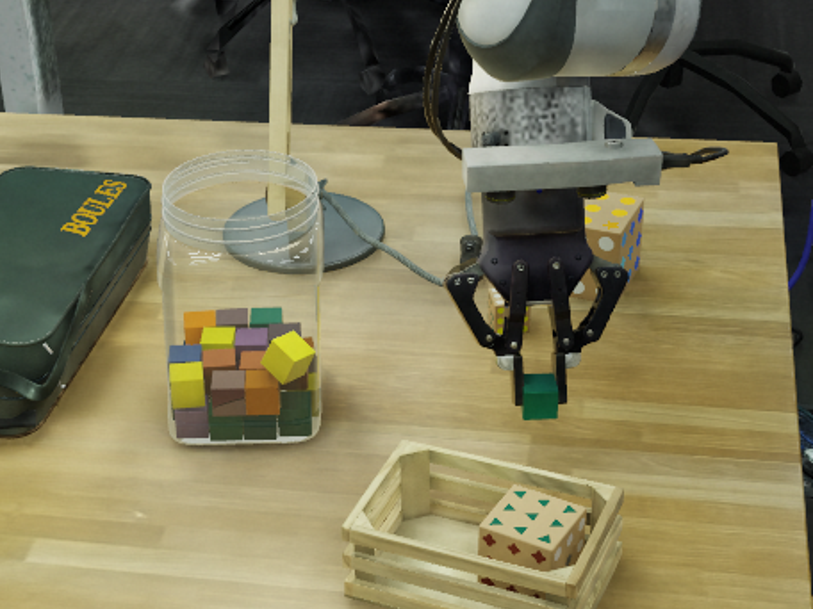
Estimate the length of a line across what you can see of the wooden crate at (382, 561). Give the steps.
Actual span ≈ 17.9 cm
Endpoints: (351, 511), (611, 576)
Span in the image = √((611 − 351)² + (576 − 511)²) = 268 px
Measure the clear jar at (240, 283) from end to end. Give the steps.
Actual span ≈ 22.3 cm
Endpoints: (240, 150), (240, 442)
Span in the image = 442 − 150 = 292 px
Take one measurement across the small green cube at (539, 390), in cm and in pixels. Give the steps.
Actual span ≈ 3.4 cm
Endpoints: (539, 374), (539, 420)
Span in the image = 420 − 374 = 46 px
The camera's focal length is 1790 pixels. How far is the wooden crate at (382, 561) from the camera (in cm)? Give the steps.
Depth = focal length × actual span ÷ span in the image = 1790 × 17.9 ÷ 268 = 119.6 cm
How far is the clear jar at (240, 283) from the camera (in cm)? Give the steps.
Depth = focal length × actual span ÷ span in the image = 1790 × 22.3 ÷ 292 = 136.7 cm
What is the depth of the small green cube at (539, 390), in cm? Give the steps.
Depth = focal length × actual span ÷ span in the image = 1790 × 3.4 ÷ 46 = 132.3 cm
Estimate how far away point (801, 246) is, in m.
3.017
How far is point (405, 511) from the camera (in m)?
1.270
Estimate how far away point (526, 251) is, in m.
1.309
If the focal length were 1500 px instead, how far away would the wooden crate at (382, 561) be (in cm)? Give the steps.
Depth = focal length × actual span ÷ span in the image = 1500 × 17.9 ÷ 268 = 100.2 cm
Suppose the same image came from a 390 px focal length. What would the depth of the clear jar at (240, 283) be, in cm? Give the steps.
Depth = focal length × actual span ÷ span in the image = 390 × 22.3 ÷ 292 = 29.8 cm
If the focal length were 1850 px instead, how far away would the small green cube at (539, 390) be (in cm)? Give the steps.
Depth = focal length × actual span ÷ span in the image = 1850 × 3.4 ÷ 46 = 136.7 cm
